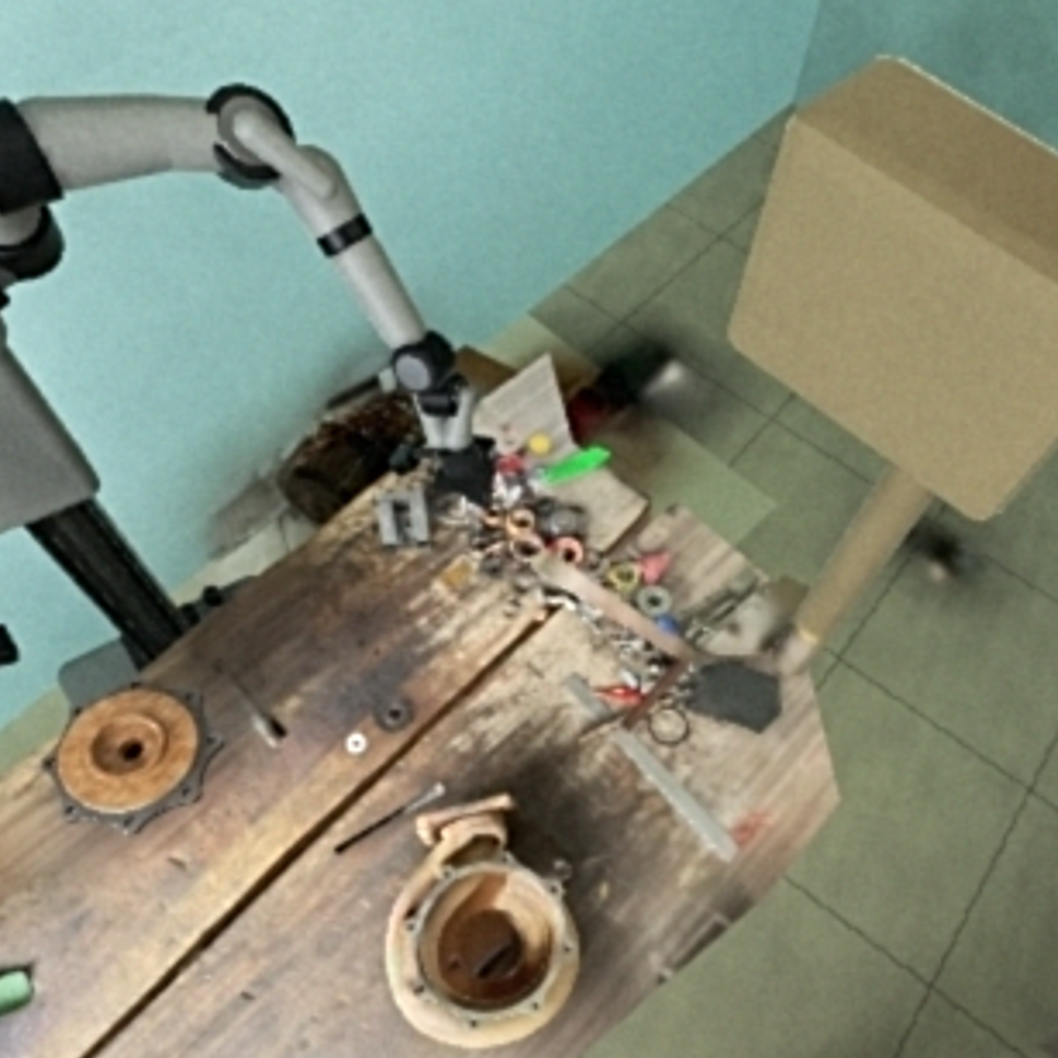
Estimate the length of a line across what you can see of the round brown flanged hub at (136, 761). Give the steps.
Actual size ≈ 16.2 cm
Opposite edges: (107, 696), (159, 813)
Size in pixels = √((159 - 107)² + (813 - 696)²) = 128 px
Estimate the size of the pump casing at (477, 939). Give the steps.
Actual size ≈ 26.2 cm
Opposite edges: (438, 810), (508, 1040)
Size in pixels = √((508 - 438)² + (1040 - 810)²) = 240 px
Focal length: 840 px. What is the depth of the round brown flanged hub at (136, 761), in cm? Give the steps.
Depth = focal length · actual size / size in pixels = 840 · 16.2 / 128 = 106.3 cm
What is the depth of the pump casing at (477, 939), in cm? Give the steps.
Depth = focal length · actual size / size in pixels = 840 · 26.2 / 240 = 91.7 cm
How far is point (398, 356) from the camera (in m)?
1.020
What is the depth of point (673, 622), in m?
1.261
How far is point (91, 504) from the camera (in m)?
1.324
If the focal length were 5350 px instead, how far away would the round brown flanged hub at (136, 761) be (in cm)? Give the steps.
Depth = focal length · actual size / size in pixels = 5350 · 16.2 / 128 = 677.1 cm
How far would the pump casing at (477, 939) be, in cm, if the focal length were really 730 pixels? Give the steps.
Depth = focal length · actual size / size in pixels = 730 · 26.2 / 240 = 79.7 cm
